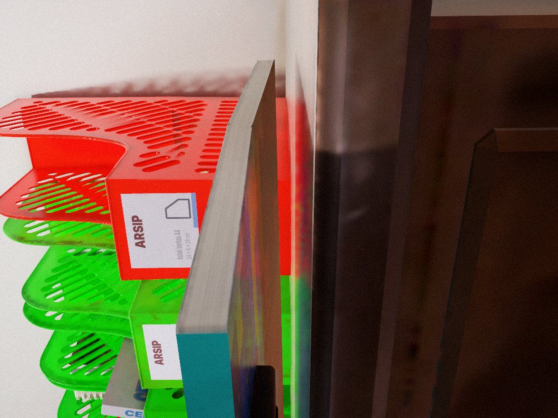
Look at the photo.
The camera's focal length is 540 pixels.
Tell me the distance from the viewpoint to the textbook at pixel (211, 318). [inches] 3.4 in.
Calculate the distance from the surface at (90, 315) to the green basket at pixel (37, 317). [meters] 0.055 m.
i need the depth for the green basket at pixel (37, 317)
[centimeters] 57.7 cm.
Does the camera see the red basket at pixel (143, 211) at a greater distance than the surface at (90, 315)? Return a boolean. False
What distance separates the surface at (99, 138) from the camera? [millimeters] 456 mm.
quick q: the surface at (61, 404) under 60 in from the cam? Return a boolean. True
